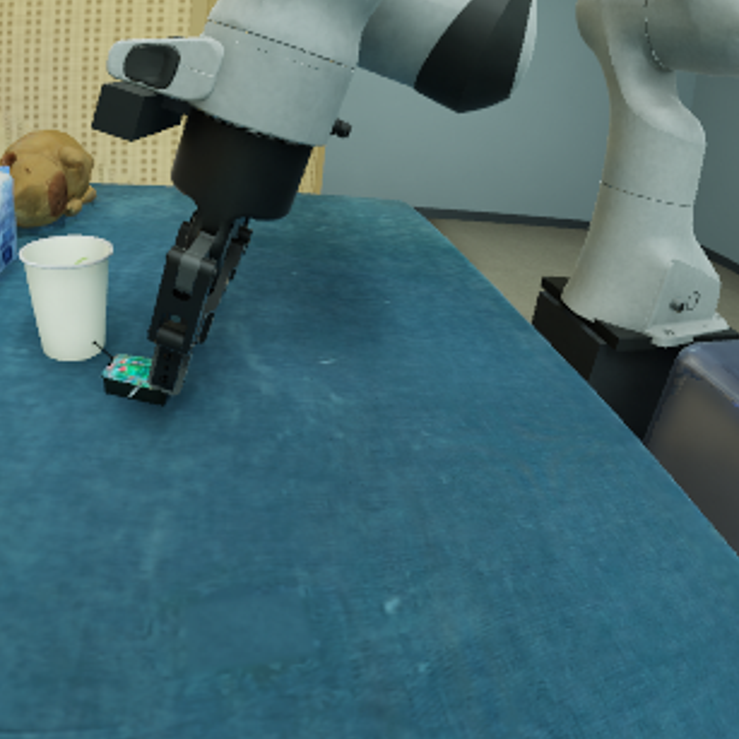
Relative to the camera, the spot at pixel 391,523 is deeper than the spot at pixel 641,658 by 72 mm.
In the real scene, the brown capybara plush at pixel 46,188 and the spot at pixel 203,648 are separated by 603 mm, point to point.
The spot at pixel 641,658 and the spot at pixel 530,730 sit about 71 mm from each other.
